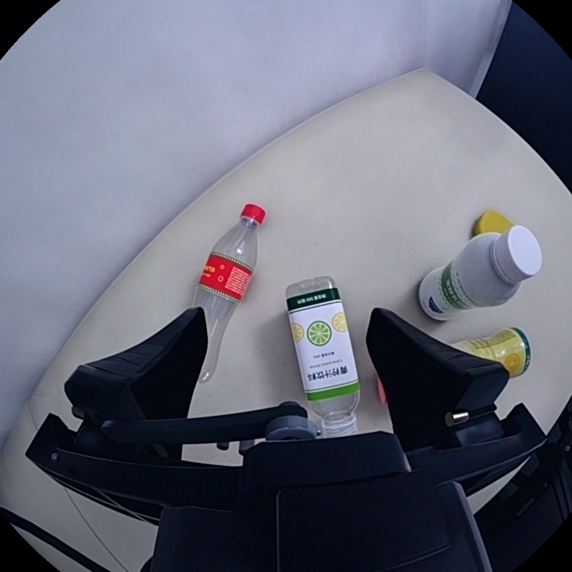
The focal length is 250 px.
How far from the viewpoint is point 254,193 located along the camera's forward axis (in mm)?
362

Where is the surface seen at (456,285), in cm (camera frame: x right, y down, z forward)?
(15.2, 0.0, 18.7)

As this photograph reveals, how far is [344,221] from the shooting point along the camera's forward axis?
1.076ft

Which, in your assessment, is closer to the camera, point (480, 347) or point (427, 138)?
point (480, 347)

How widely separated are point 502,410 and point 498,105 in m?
1.111

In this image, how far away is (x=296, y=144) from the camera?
374 millimetres

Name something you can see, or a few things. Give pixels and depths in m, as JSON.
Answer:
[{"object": "clear soda bottle", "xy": [222, 273], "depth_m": 0.276}, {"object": "juice bottle", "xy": [327, 393], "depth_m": 0.229}]

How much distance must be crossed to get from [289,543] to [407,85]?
2.122ft

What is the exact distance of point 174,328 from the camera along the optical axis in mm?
88

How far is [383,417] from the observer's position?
0.263m

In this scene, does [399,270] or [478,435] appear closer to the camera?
[478,435]

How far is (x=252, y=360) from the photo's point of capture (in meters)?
0.306

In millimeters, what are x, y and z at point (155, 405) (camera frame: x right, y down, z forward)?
(-38, 35, 61)

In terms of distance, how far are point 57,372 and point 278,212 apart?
22.42 inches

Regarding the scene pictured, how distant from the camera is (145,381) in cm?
5.7

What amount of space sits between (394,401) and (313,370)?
154 mm

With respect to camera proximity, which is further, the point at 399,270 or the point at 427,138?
the point at 427,138

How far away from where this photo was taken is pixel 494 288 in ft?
0.478
